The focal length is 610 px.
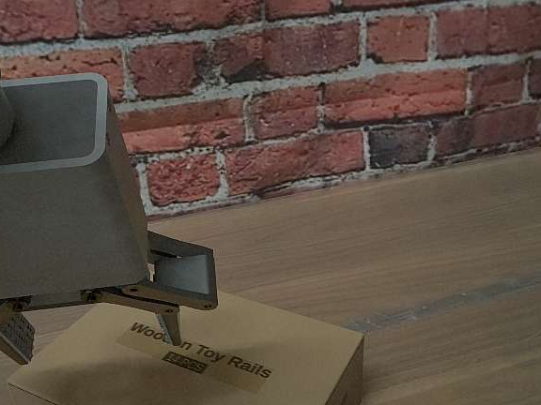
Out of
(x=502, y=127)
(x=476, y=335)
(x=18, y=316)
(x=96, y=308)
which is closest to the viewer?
(x=18, y=316)

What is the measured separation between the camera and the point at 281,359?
417 millimetres

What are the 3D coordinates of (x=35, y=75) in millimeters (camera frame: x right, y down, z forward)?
(-238, -129, 617)

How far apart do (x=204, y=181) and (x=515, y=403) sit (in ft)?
1.393

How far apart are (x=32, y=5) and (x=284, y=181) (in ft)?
1.156

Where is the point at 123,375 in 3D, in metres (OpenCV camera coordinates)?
(-0.099, 0.117, 0.410)

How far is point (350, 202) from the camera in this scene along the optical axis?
0.755 m

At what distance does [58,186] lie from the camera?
21.1 cm

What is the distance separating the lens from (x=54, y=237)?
23.9 cm

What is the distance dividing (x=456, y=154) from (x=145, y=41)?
447 millimetres

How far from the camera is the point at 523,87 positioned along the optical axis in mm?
823

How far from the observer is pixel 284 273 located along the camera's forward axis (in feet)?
2.053

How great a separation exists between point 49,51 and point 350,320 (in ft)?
1.307

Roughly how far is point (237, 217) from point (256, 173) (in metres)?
0.064

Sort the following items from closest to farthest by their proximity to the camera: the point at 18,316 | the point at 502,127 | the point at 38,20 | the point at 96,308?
the point at 18,316 → the point at 96,308 → the point at 38,20 → the point at 502,127

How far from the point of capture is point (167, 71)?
0.665 metres

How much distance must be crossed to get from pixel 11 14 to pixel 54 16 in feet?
0.127

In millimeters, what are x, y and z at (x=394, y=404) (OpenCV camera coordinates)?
(96, 156, 466)

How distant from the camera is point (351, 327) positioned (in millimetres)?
547

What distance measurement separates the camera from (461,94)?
79.1 cm

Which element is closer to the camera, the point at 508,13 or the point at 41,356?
the point at 41,356

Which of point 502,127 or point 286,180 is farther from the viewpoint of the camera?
point 502,127

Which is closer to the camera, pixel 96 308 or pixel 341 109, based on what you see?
pixel 96 308
